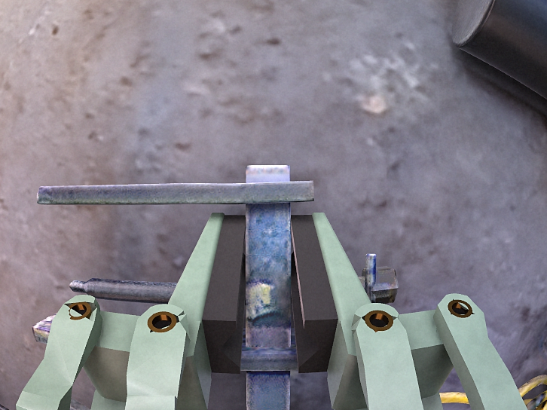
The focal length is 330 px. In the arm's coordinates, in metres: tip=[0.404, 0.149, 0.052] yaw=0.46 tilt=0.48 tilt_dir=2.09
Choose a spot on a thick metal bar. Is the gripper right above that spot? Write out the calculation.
Thick metal bar: at (497, 6)
Spot straight below the gripper: (269, 236)
Offset right in the picture ≈ 0.100 m
Offset up in the picture ≈ 0.096 m
Picture right, in the arm's axes = (cos(yaw), sin(yaw)) = (cos(0.46), sin(0.46)) = (0.896, 0.444)
Picture up, in the arm's axes = (-sin(yaw), cos(yaw)) = (-0.444, 0.896)
Move = offset right × picture right + offset up × picture up = 0.100 × (0.896, 0.444) + 0.096 × (-0.444, 0.896) = (0.047, 0.130) m
Target = tip + move = (0.404, 0.149) + (0.047, 0.130) = (0.451, 0.279) m
Distance to move = √(0.047² + 0.130²) = 0.138 m
Lined up (within 0.02 m)? 0.138 ≥ 0.02, so no
